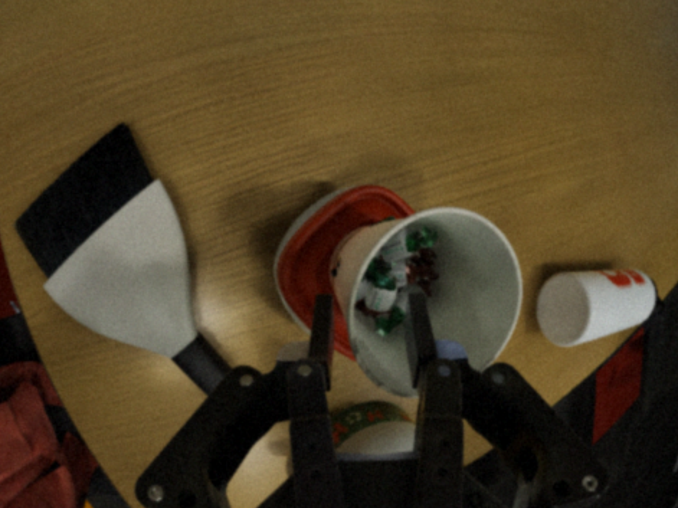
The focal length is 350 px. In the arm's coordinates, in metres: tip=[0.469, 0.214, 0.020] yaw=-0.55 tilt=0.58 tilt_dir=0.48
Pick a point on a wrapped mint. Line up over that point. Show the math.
Wrapped mint: pixel (379, 291)
Spot straight below the gripper: (335, 287)
Offset right in the picture: about 0.023 m
Offset up in the picture: about -0.001 m
Picture right, in the arm's axes = (cos(yaw), sin(yaw)) = (cos(-0.55), sin(-0.55)) = (0.853, -0.523)
Picture up, in the arm's axes = (-sin(yaw), cos(yaw)) = (0.523, 0.853)
Move = offset right * picture right + offset up * picture up = 0.023 * (0.853, -0.523) + (-0.001) * (0.523, 0.853) = (0.019, -0.013) m
Target = tip + move = (0.469, 0.214) + (0.019, -0.013) = (0.488, 0.201) m
Distance to move = sqrt(0.019^2 + (-0.013)^2) = 0.023 m
Lined up to begin with (within 0.02 m)? 0.023 >= 0.02, so no
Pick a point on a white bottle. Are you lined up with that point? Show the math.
White bottle: pixel (585, 302)
Spot straight below the gripper: (335, 287)
Offset right in the picture: about 0.294 m
Offset up in the picture: about -0.049 m
Picture right, in the arm's axes = (cos(yaw), sin(yaw)) = (cos(-0.55), sin(-0.55)) = (0.853, -0.523)
Picture up, in the arm's axes = (-sin(yaw), cos(yaw)) = (0.523, 0.853)
Move = offset right * picture right + offset up * picture up = 0.294 * (0.853, -0.523) + (-0.049) * (0.523, 0.853) = (0.225, -0.196) m
Target = tip + move = (0.469, 0.214) + (0.225, -0.196) = (0.694, 0.018) m
Distance to move = sqrt(0.225^2 + (-0.196)^2) = 0.298 m
Lined up (within 0.02 m)? 0.298 >= 0.02, so no
